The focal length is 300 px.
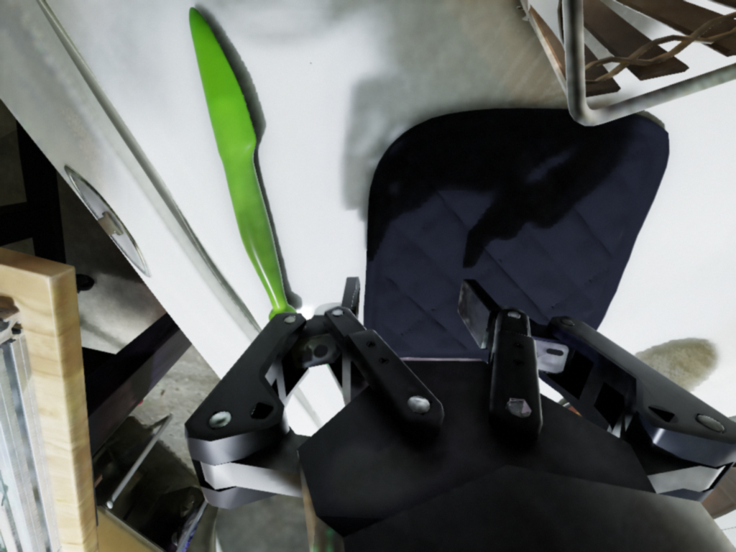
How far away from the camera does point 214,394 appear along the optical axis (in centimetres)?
7.9

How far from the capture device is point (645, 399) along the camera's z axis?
0.082m

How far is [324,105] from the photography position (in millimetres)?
162

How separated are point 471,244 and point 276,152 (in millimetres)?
130

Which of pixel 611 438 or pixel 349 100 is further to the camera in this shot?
pixel 349 100

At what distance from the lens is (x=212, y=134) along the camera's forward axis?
16.8cm

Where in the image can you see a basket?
(568, 51)

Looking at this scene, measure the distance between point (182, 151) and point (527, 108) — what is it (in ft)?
0.636

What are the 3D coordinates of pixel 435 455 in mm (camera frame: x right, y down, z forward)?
(16, 42, 69)

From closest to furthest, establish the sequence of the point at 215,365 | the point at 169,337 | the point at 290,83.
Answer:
the point at 290,83 < the point at 215,365 < the point at 169,337

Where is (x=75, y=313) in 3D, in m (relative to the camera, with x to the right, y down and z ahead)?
(-0.334, 0.043, 0.336)

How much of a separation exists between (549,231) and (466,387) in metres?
0.138

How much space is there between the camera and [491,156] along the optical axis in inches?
6.50

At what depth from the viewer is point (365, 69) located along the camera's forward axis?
0.155 m

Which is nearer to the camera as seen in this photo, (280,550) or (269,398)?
(269,398)

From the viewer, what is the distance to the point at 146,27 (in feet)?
0.488

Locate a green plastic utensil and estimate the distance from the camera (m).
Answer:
[227,91], 0.150 m

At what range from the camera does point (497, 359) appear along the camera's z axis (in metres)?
0.092

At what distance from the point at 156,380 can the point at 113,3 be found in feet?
2.138
